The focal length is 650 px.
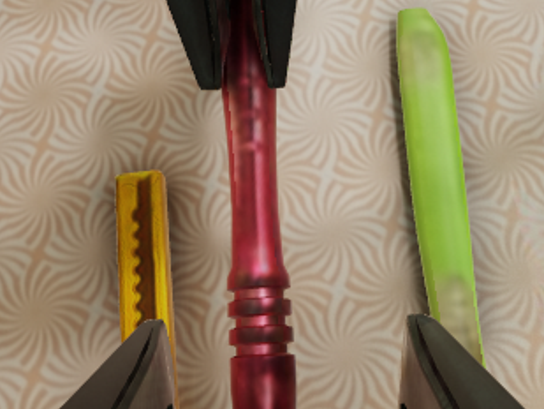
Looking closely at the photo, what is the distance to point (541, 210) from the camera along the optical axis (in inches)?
7.37

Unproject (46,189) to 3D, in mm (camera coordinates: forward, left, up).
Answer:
(195, 68, 5)

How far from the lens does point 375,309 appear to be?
18.3cm

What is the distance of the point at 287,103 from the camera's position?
0.198m

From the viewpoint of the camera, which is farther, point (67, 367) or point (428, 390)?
point (67, 367)

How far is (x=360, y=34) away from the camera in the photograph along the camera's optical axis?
0.203 m

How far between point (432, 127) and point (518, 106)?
0.032 m

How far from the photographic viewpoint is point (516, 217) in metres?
0.187

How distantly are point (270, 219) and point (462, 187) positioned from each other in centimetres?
8.6

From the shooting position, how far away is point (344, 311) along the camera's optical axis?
0.183m

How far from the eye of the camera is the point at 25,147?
19.9cm

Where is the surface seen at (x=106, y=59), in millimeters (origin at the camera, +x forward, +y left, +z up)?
(205, 53, 47)

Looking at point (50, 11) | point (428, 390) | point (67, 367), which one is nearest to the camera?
point (428, 390)

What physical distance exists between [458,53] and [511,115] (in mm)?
25

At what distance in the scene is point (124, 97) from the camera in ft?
0.661

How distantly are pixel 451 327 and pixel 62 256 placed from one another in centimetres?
11.1

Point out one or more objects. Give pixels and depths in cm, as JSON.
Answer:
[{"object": "red screwdriver", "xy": [249, 143], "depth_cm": 11.4}, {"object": "green toothbrush", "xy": [421, 85], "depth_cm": 18.6}]
